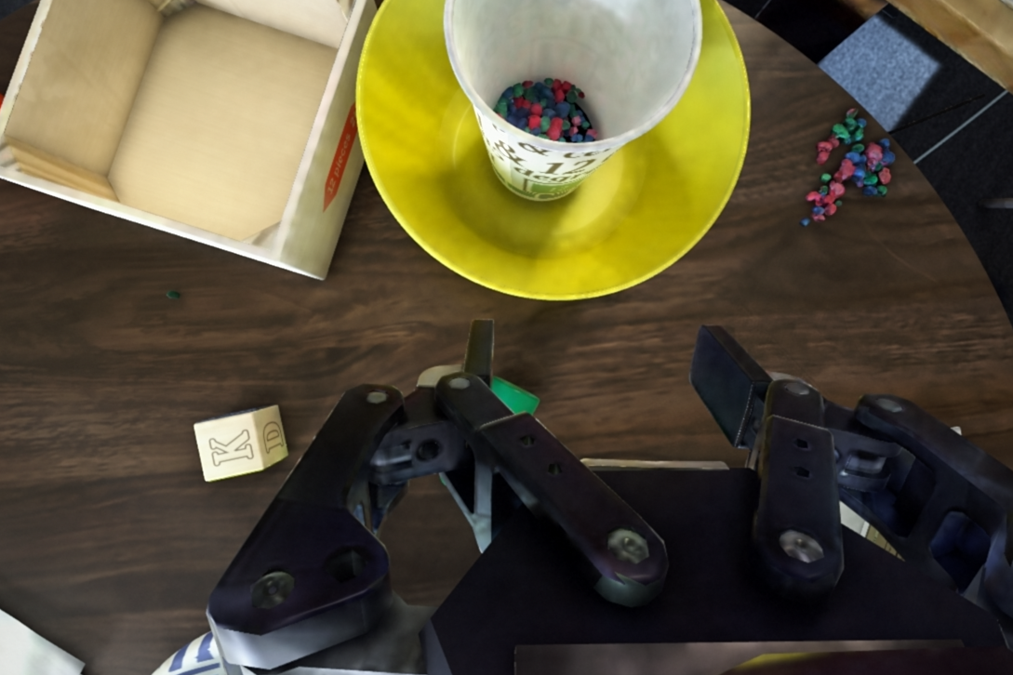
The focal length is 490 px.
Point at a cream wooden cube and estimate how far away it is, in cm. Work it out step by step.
Position in the image: (222, 455)
Edges: (235, 412), (247, 473)
Size in the image = √((247 - 235)² + (473 - 412)²) = 62 px
Actual size ≈ 3.0 cm
Distance = focal length · actual size / size in the image = 490 · 3.0 / 62 = 23.7 cm
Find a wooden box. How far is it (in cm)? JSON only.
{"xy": [177, 80], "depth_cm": 27.3}
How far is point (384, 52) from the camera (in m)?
0.224
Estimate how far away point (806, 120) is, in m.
0.293
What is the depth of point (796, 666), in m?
0.042
